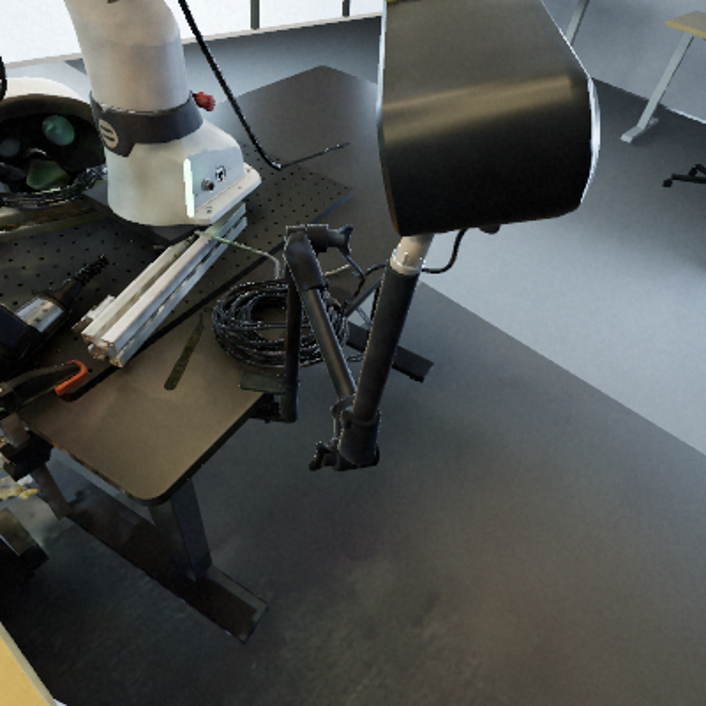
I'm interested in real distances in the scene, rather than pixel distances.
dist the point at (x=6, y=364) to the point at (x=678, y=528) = 174.9 cm
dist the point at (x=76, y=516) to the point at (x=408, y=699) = 88.2 cm
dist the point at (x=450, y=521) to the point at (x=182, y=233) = 110.2 cm
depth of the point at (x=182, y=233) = 69.2 cm
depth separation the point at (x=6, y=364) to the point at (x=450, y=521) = 87.4 cm
